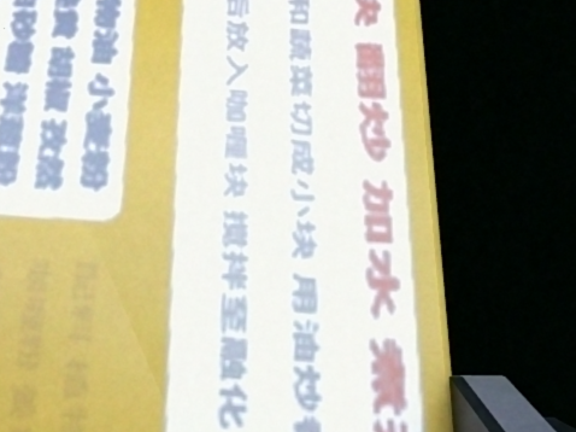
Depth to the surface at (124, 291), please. I'd estimate 89 millimeters.
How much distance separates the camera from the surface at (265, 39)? 100 millimeters.
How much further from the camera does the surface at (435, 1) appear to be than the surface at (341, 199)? The surface at (435, 1) is 127 millimeters farther back.
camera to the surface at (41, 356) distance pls 86 millimeters, roughly.
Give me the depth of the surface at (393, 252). Estimated at 93 millimeters.
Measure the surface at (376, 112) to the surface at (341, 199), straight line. Somewhere around 13 millimeters.
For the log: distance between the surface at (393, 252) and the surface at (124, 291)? They're about 33 millimeters apart.
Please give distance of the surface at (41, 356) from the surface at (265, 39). Close to 50 millimeters.
